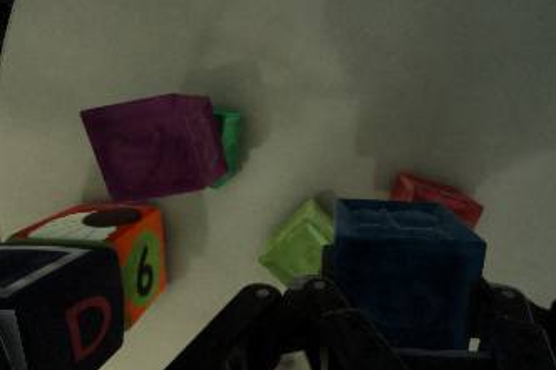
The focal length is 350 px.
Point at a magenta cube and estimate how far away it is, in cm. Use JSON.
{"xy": [131, 133], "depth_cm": 19.5}
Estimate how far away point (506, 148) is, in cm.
29.6
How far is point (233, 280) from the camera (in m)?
0.338
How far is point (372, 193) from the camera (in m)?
0.310
